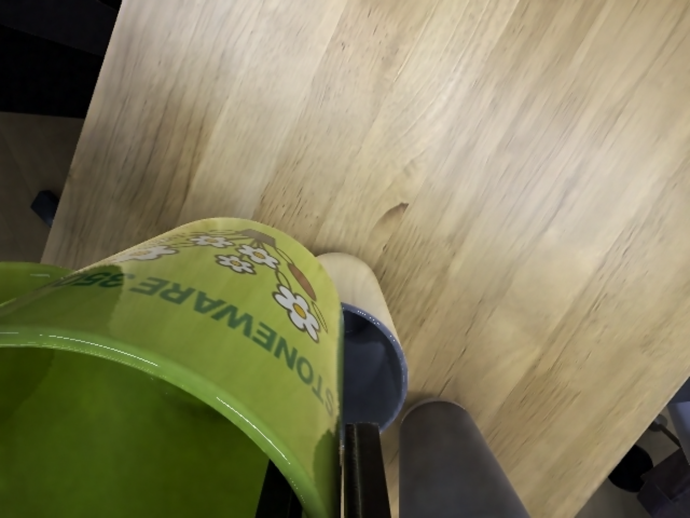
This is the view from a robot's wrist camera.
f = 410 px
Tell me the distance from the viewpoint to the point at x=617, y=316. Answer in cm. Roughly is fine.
33 centimeters

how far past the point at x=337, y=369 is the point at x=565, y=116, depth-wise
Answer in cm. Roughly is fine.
18 centimeters

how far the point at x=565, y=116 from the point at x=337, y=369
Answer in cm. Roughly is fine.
27 centimeters

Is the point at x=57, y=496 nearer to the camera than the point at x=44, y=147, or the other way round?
the point at x=57, y=496

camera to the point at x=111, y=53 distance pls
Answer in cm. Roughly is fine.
29 centimeters

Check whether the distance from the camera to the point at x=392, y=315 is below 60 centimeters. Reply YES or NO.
YES

